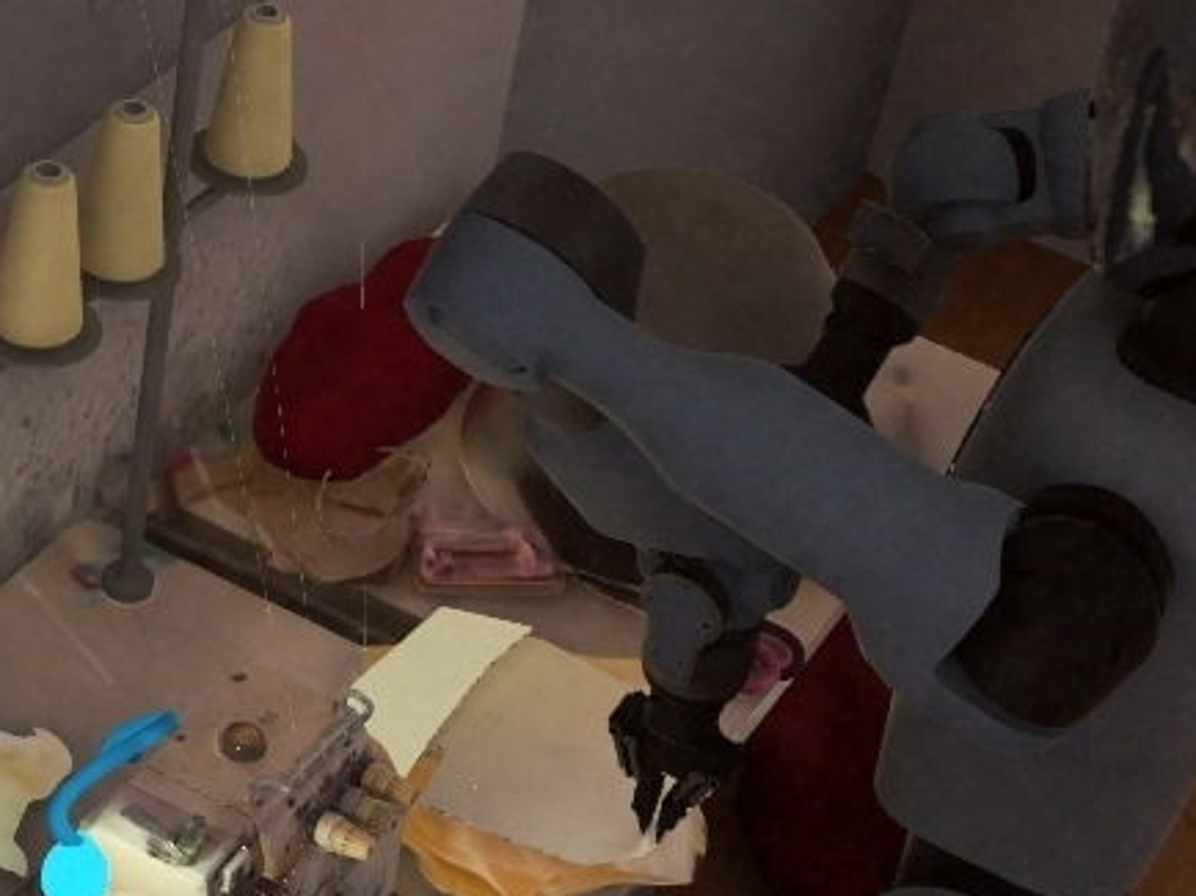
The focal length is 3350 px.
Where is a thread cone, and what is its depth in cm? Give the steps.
Pixel: (45, 205)
Edge pixels: (34, 163), (34, 346)
Size in the image = 346 - 163 = 183 px
True size ≈ 12.3 cm
Distance = focal length × true size / size in the image = 3350 × 12.3 / 183 = 225.2 cm
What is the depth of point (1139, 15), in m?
1.804
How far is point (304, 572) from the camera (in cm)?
258.8
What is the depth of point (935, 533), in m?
1.793
